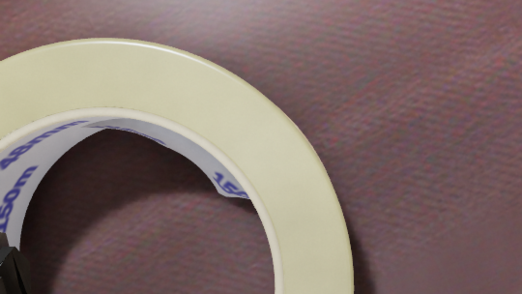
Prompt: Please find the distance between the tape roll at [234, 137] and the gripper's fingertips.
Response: 1.7in

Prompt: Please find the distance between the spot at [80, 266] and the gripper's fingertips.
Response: 4.1in

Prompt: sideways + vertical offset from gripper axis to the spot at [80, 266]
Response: left 2.6in and down 2.0in

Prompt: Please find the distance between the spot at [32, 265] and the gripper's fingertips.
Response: 4.5in

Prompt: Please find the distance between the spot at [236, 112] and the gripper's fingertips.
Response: 1.9in

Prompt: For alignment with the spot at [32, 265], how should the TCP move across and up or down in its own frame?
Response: left 3.1in and down 2.0in

